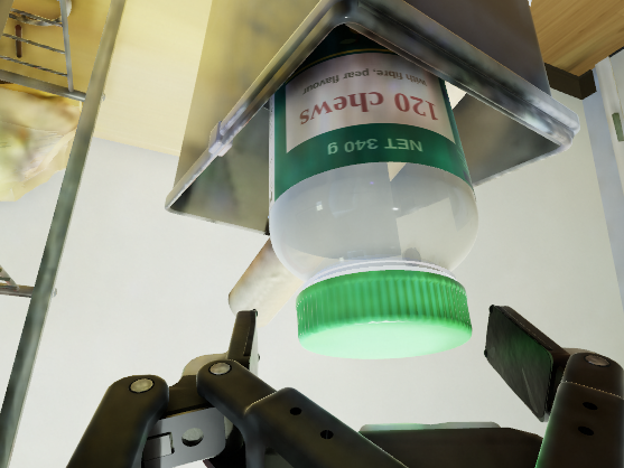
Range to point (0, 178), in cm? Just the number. 69.9
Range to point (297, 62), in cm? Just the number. 16.2
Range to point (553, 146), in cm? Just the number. 22.0
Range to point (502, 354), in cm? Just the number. 14.8
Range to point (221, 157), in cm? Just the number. 34.4
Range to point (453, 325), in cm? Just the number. 13.5
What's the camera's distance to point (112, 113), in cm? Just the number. 80.5
